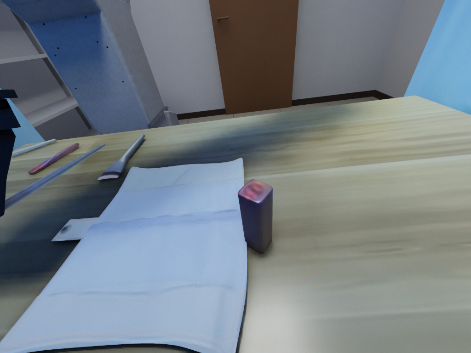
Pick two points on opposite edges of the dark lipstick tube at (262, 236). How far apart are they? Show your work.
Actual size ≈ 2.7 cm
Edge pixels: (244, 239), (272, 235)
Size in the image = sqrt((272 - 244)^2 + (239 - 235)^2) = 28 px
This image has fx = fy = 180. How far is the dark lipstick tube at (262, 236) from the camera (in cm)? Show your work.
Depth = focal length * actual size / size in the image = 180 * 2.7 / 28 = 17.4 cm
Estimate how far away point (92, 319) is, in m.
0.145
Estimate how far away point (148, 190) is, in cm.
27.3
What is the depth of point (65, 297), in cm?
16.1
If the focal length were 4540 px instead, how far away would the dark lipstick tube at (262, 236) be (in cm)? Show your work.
Depth = focal length * actual size / size in the image = 4540 * 2.7 / 28 = 437.8 cm
